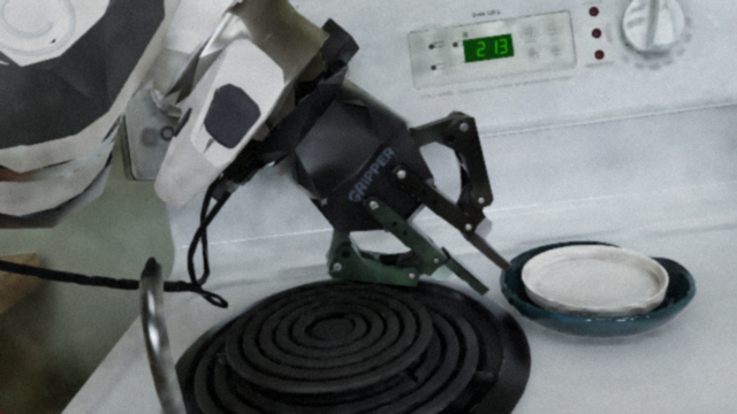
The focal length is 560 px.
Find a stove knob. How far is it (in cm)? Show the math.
Position in the image: (640, 20)
Opposite edges: (620, 27), (683, 27)
Size in pixels = 683 - 620 = 63 px
Real size ≈ 5.0 cm
Distance from the camera = focal length · real size / size in pixels = 560 · 5.0 / 63 = 44.4 cm
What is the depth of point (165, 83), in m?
0.292
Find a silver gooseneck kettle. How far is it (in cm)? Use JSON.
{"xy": [147, 280], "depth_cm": 22.2}
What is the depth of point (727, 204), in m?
0.536
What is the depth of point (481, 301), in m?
0.421
